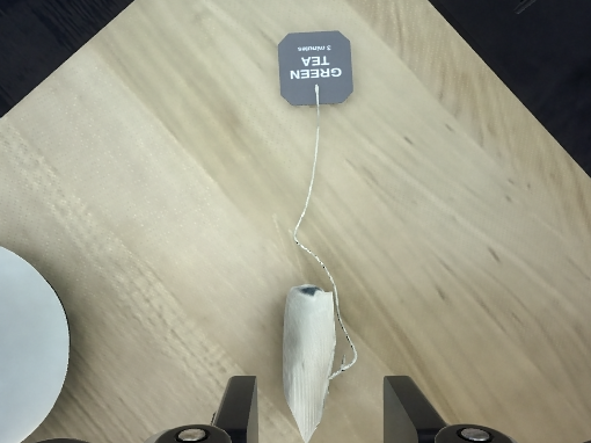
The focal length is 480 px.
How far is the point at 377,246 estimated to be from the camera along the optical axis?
0.188 meters

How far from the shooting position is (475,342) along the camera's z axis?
188 mm

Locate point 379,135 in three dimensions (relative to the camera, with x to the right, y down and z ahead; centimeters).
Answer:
(3.3, -3.4, 18.9)

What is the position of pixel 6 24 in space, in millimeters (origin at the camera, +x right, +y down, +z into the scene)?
(-636, -432, 1060)

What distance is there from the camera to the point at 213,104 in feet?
0.616

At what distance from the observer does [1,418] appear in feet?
0.434

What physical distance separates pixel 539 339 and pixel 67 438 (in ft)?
0.568

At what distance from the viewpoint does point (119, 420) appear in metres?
0.185

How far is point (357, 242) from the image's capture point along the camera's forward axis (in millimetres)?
188

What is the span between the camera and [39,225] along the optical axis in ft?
0.609

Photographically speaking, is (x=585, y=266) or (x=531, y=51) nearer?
(x=585, y=266)

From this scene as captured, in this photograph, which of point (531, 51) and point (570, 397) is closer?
point (570, 397)

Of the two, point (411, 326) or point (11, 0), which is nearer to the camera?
point (411, 326)

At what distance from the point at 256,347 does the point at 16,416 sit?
0.265ft

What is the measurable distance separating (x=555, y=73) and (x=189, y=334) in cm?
115.2

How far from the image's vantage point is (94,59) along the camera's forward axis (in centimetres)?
18.7

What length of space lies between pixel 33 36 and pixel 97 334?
3.625 ft
